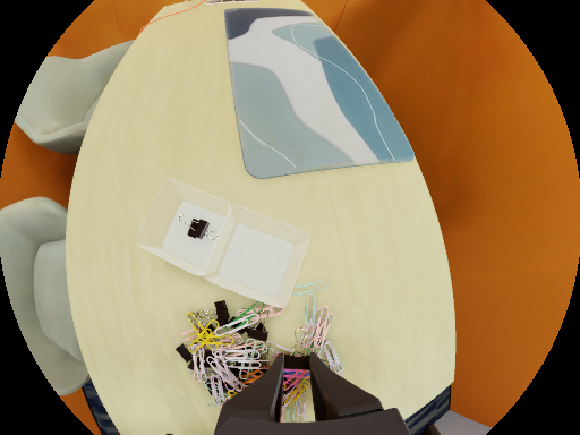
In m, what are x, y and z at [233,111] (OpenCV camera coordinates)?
(-0.083, -0.157, 0.263)

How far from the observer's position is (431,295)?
24.2cm

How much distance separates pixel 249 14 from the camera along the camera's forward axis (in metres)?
0.384

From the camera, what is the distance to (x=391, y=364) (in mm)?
204

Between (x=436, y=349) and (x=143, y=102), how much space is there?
65.0 centimetres

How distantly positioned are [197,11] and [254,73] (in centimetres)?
50.9

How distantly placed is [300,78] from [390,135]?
0.191m

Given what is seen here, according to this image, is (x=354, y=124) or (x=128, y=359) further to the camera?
(x=354, y=124)

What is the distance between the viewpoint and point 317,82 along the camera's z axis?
312 millimetres

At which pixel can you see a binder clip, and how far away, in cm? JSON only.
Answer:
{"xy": [303, 364], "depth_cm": 11.9}

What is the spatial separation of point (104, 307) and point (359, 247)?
0.341 m

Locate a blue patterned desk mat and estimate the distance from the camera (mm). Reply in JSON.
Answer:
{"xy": [283, 69], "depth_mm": 308}

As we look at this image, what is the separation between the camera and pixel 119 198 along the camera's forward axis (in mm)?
200

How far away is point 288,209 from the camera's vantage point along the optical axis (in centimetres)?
23.7

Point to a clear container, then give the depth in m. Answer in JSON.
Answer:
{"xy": [258, 246], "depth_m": 0.218}

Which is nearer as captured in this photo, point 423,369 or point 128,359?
point 128,359

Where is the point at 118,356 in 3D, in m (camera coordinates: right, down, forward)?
(-0.219, 0.177, 0.145)

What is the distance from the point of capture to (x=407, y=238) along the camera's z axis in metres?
0.258

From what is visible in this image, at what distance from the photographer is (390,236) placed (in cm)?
25.4

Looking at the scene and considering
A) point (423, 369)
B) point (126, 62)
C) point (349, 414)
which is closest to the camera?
point (349, 414)
